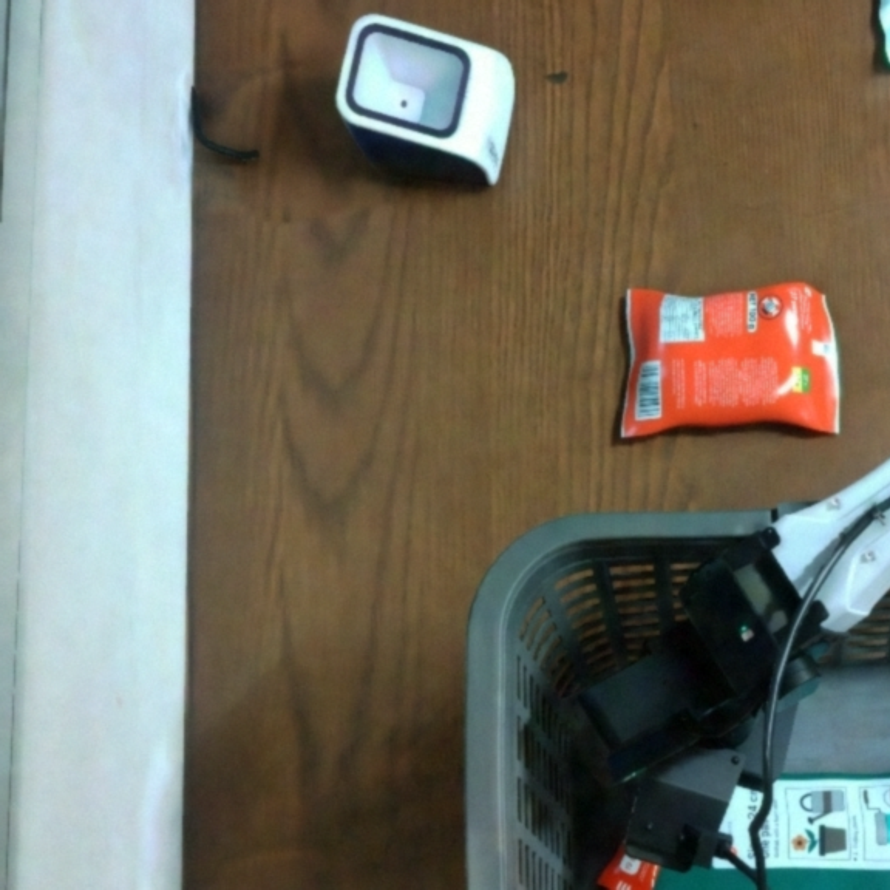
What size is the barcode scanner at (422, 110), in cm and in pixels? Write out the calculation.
Actual span ≈ 10.8 cm
Edge pixels: (407, 179), (440, 32)
Span in the image = sqrt((440 - 407)^2 + (179 - 32)^2) = 151 px
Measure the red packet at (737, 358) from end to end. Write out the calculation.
Actual span ≈ 14.4 cm
Edge pixels: (630, 361), (835, 357)
Span in the image = sqrt((835 - 630)^2 + (361 - 357)^2) = 205 px
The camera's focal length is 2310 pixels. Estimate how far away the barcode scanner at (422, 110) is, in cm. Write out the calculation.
Distance from the camera = focal length * actual span / span in the image = 2310 * 10.8 / 151 = 165.2 cm
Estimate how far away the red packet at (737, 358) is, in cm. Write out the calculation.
Distance from the camera = focal length * actual span / span in the image = 2310 * 14.4 / 205 = 162.3 cm
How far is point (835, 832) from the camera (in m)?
1.477
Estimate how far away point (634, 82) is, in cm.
171.0
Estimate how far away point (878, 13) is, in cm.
171.8
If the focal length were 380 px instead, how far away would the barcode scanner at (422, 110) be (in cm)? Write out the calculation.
Distance from the camera = focal length * actual span / span in the image = 380 * 10.8 / 151 = 27.2 cm
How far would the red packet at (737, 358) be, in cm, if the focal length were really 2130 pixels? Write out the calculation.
Distance from the camera = focal length * actual span / span in the image = 2130 * 14.4 / 205 = 149.6 cm
